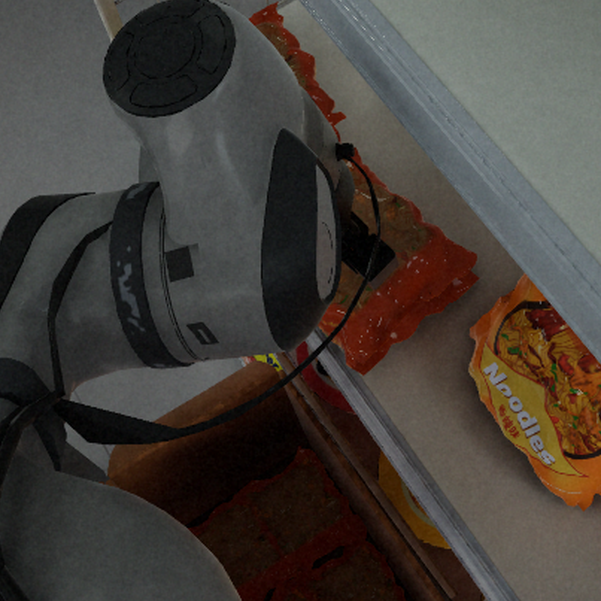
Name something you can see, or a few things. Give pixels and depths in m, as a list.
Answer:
- packet (304,504): 1.412 m

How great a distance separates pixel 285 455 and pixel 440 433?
641 millimetres

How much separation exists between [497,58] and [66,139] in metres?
1.596

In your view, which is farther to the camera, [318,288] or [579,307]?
[318,288]

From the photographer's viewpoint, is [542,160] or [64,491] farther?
[542,160]

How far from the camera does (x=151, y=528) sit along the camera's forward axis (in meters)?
0.345

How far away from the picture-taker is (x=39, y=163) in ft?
6.444

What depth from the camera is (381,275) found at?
717 millimetres

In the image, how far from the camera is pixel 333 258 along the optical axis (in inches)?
21.12

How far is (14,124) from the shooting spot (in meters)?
1.999

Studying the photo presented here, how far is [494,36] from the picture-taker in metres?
0.498

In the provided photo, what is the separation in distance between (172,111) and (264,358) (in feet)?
3.588

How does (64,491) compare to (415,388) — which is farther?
(415,388)

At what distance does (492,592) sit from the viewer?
0.816 m

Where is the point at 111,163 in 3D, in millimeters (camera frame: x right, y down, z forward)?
(-364, -264, 1952)

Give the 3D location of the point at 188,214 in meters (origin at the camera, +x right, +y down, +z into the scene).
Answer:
(-0.053, -0.041, 0.485)

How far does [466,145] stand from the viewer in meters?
0.481

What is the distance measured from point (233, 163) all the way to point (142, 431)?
13.7 centimetres
